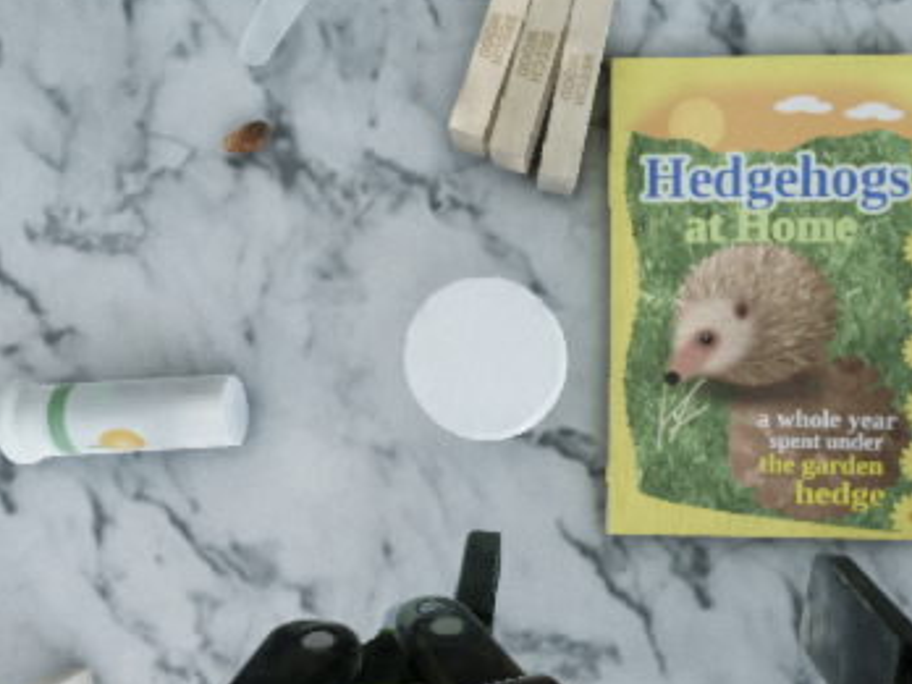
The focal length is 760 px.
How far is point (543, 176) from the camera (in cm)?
29.6
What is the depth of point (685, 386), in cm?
30.8
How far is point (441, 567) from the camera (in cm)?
32.2
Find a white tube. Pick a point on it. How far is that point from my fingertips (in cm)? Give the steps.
Where the fingertips would meet: at (646, 571), depth ≈ 16.8 cm
White tube: at (74, 412), depth ≈ 29.5 cm
Forward = object depth - fingertip depth = 29.5 - 16.8 = 12.7 cm
Right of the fingertips ≈ -19.7 cm
Down from the fingertips ≈ -3.7 cm
Straight-line distance = √(forward² + right² + down²) = √(12.7² + (-19.7)² + (-3.7)²) = 23.7 cm
